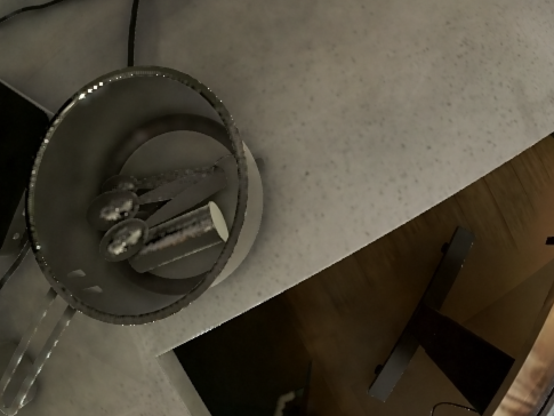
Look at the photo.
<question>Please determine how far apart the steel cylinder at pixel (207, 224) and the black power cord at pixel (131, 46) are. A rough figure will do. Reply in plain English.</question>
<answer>The estimated distance from the black power cord at pixel (131, 46) to the steel cylinder at pixel (207, 224) is 0.20m.</answer>
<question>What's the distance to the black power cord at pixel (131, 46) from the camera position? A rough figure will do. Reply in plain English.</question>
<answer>The black power cord at pixel (131, 46) sits 0.31m from the camera.</answer>
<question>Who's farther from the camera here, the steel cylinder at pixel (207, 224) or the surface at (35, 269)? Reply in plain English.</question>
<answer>In this photo, of the steel cylinder at pixel (207, 224) and the surface at (35, 269), the more distant one is the surface at (35, 269).</answer>
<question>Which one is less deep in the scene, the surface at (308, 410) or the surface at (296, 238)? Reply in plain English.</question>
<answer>Between the surface at (308, 410) and the surface at (296, 238), the one more in the foreground is the surface at (296, 238).</answer>
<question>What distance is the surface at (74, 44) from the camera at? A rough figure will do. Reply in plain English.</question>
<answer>The estimated depth of the surface at (74, 44) from the camera is 0.36m.</answer>
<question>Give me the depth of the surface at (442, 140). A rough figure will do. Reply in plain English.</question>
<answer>The distance from the camera to the surface at (442, 140) is 0.29m.</answer>
